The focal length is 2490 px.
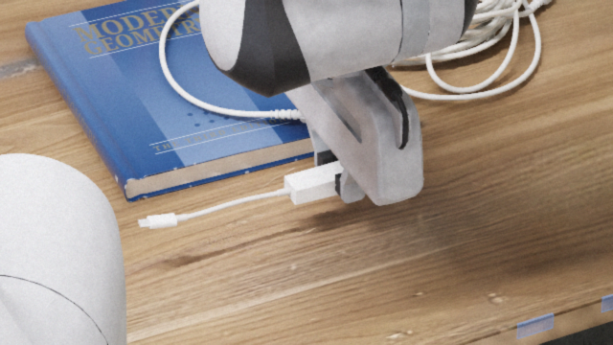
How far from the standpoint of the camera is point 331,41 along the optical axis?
156.5cm

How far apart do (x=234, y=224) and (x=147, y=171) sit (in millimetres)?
78

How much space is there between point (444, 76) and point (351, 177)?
0.250 meters

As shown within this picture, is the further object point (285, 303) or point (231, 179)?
point (231, 179)

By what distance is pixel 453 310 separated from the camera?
1753 millimetres

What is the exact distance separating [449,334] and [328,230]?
0.482 ft

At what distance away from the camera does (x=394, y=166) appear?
169.3 centimetres

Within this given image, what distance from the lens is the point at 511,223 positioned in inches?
72.29

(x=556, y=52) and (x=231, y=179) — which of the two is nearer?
(x=231, y=179)

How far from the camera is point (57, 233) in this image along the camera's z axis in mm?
1171

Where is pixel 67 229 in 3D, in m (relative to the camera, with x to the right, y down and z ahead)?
(-0.113, 0.027, 1.177)

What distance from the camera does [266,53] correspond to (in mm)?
1550

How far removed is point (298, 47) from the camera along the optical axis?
5.102ft

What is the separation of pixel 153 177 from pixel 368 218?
0.163 m

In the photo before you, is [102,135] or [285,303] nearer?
[285,303]

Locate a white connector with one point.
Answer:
(318, 186)

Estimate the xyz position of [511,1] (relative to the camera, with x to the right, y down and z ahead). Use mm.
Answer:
(167, -139, 2031)

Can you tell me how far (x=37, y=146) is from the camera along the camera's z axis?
1.918m
